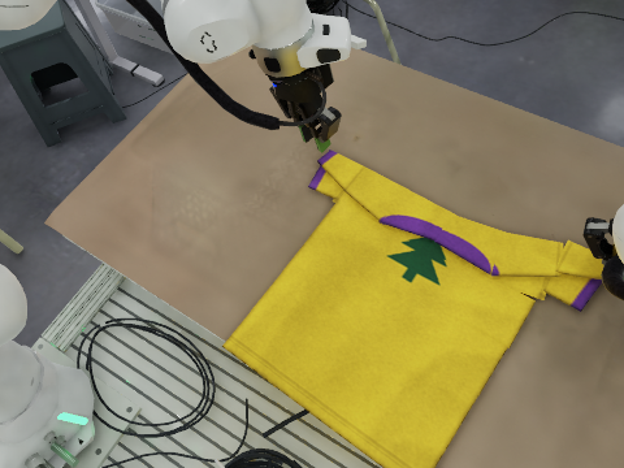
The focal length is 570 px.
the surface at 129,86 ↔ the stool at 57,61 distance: 40.4 cm
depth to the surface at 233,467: 85.3 cm
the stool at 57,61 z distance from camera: 201.9 cm
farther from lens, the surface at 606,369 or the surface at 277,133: The surface at 277,133
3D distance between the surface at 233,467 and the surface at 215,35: 61.1 cm
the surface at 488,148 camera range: 95.6 cm
